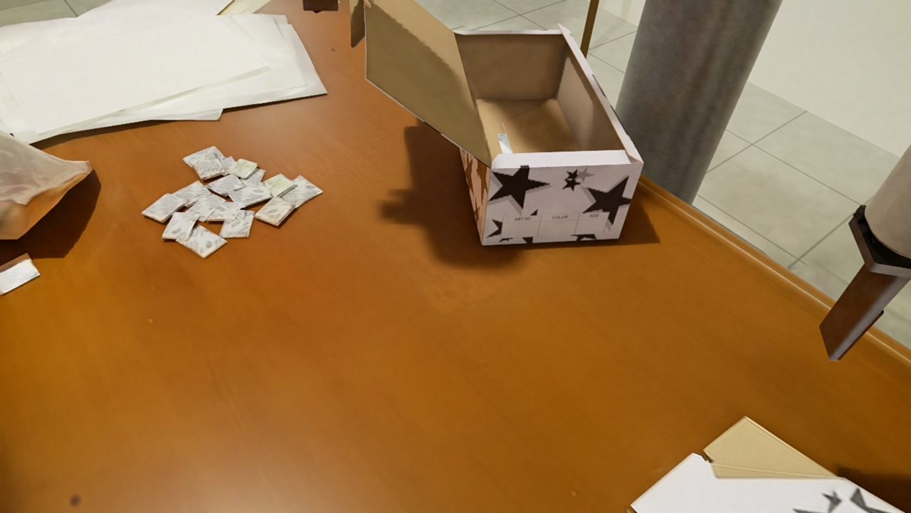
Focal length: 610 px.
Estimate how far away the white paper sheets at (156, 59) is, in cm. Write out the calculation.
Actual size ≈ 28.6 cm
Endpoints: (16, 99), (238, 37)
Apparent size = √((238 − 16)² + (99 − 37)²) = 230 px
Depth = focal length × actual size / apparent size = 610 × 28.6 / 230 = 75.9 cm
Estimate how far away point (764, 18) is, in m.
0.71
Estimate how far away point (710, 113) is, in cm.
79.2
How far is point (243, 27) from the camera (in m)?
0.91
